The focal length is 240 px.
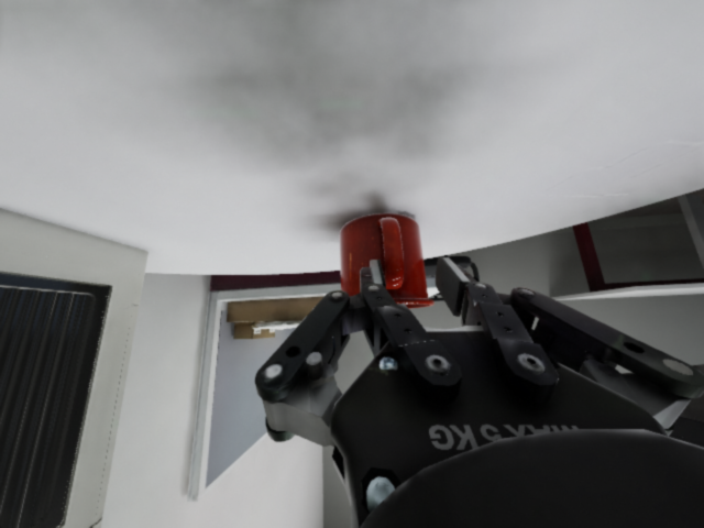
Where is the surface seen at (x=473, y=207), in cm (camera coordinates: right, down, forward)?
(10.7, -5.0, 21.1)

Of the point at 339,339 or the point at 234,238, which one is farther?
the point at 234,238

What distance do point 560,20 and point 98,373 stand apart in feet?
1.307

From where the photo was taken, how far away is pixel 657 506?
26 mm

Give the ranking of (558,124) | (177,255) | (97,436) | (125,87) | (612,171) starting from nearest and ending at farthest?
(125,87) < (558,124) < (612,171) < (97,436) < (177,255)

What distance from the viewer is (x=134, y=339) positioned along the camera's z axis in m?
0.574

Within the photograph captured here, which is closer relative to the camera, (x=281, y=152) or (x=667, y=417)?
(x=667, y=417)

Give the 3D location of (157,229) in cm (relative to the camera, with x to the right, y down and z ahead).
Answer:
(-18.7, -3.3, 23.1)

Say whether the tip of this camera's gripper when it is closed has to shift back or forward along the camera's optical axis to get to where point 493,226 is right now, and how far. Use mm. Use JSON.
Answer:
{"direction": "forward", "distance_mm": 91}

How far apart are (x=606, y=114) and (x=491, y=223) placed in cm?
13.8

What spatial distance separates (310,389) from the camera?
0.075 metres

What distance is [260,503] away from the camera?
106.2 centimetres

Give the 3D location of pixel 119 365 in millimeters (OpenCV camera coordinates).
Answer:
(-245, 107, 252)

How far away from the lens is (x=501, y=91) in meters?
0.103

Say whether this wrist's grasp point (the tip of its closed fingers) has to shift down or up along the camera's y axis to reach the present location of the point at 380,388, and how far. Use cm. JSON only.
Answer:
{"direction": "down", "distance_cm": 3.0}

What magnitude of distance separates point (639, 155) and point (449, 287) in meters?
0.147

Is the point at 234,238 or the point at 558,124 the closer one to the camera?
the point at 558,124

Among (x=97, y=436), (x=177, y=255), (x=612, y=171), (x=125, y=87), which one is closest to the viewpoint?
(x=125, y=87)

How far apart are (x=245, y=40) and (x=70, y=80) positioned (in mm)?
73

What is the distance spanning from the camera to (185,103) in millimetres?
103

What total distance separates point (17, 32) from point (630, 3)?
194mm

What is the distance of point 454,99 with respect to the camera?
0.347 feet

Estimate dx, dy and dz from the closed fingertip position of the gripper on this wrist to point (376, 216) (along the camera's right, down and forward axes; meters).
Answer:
(-0.016, -0.047, 0.041)

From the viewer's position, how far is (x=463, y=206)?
20.8cm

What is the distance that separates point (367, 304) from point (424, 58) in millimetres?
98

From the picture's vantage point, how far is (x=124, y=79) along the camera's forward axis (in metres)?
0.092

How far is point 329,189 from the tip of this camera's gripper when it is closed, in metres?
0.081
